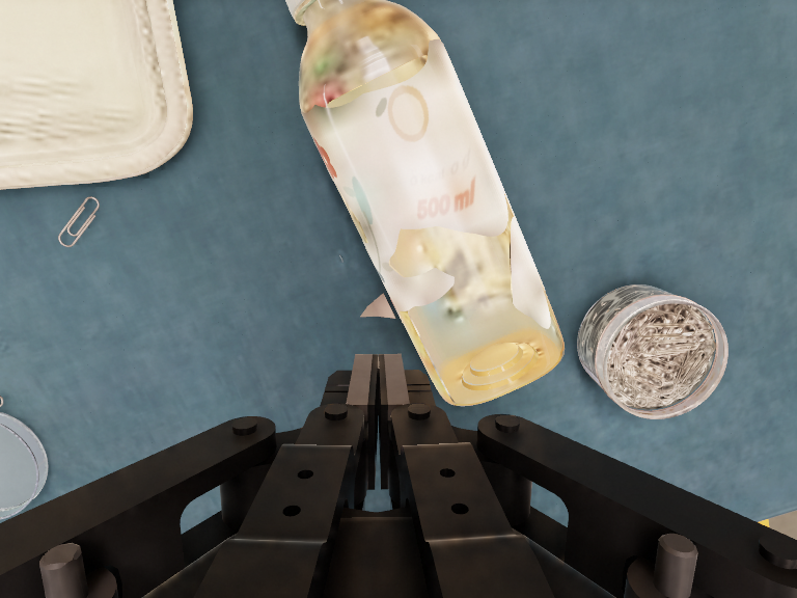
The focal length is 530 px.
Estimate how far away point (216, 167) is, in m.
0.246
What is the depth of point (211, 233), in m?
0.253
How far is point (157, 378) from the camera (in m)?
0.270
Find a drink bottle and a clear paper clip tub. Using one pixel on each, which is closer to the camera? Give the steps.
Drink bottle: at (426, 254), depth ≈ 19.9 cm
Clear paper clip tub: at (610, 318), depth ≈ 24.8 cm
Compare the depths: 19.9 < 24.8
Answer: drink bottle
